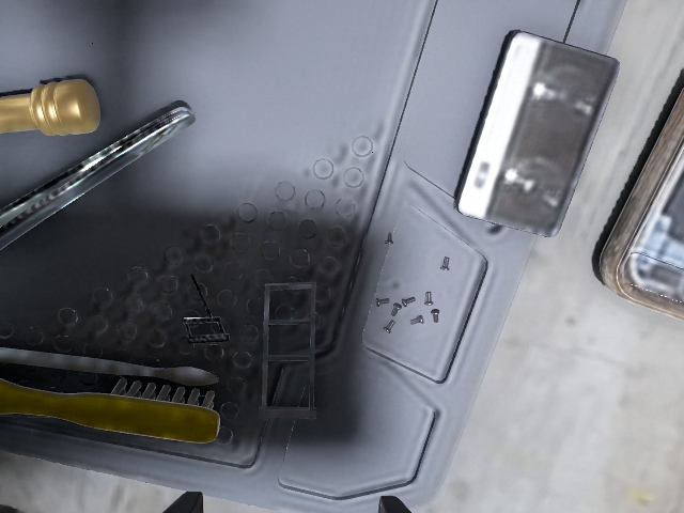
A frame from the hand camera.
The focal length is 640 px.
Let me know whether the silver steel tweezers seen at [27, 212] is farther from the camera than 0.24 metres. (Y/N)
N

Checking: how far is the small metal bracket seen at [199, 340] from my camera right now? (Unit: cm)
18 centimetres

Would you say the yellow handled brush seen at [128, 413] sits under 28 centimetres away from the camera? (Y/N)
Y

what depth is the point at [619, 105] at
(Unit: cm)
17 centimetres

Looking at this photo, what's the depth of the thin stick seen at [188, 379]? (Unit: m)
0.18 metres

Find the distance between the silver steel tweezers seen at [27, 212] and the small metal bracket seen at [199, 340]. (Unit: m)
0.05 metres

